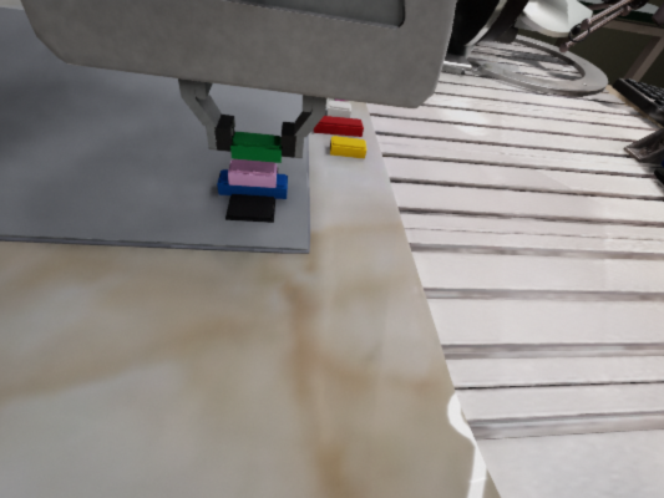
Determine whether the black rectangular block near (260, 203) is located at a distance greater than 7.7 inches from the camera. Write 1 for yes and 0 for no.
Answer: 1
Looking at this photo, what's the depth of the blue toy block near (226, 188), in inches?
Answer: Approx. 9.6 inches.
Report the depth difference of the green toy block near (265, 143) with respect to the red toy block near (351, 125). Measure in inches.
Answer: Approx. -4.3 inches.
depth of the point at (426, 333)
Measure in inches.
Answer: Approx. 7.7 inches.
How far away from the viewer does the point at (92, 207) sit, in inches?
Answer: Approx. 8.9 inches.
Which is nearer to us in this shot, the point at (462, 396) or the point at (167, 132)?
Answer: The point at (462, 396).
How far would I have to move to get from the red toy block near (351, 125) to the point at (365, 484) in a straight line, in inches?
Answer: Approx. 11.3 inches.
